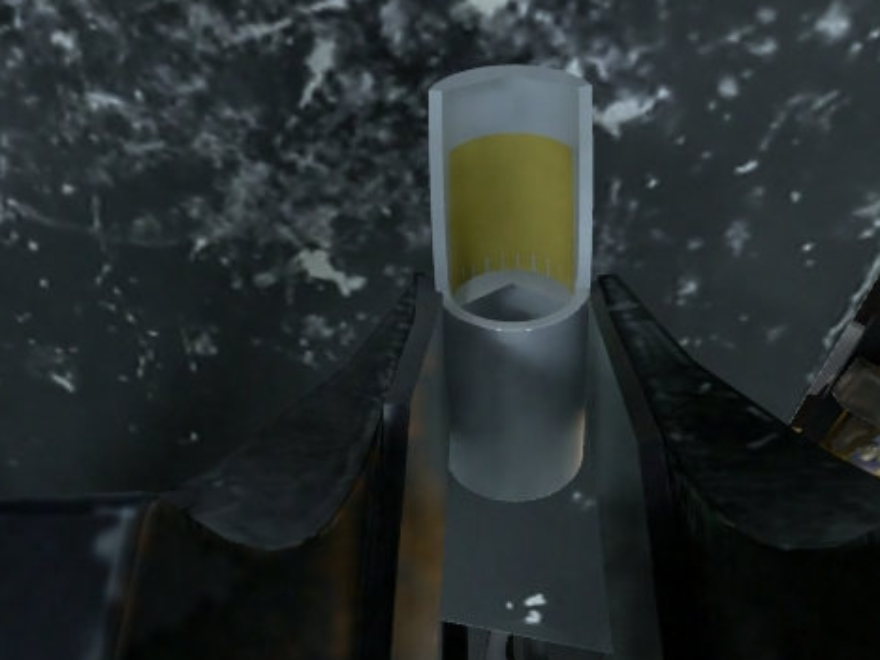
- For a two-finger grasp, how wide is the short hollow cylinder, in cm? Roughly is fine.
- It measures about 2 centimetres.
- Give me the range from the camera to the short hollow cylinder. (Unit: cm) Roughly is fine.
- 13 centimetres from the camera.
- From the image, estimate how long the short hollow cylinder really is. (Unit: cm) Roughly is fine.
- 6 centimetres.
